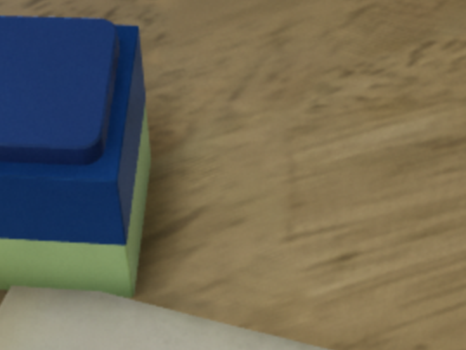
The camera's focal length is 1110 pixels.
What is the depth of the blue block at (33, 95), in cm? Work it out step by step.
True size ≈ 3.7 cm
Endpoints: (26, 240), (38, 17)
Size in the image = √((38 - 26)² + (240 - 17)²) = 223 px
Depth = focal length × true size / size in the image = 1110 × 3.7 / 223 = 18.4 cm
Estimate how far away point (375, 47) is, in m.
0.23
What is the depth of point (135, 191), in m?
0.20
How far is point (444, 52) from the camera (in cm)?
22.7
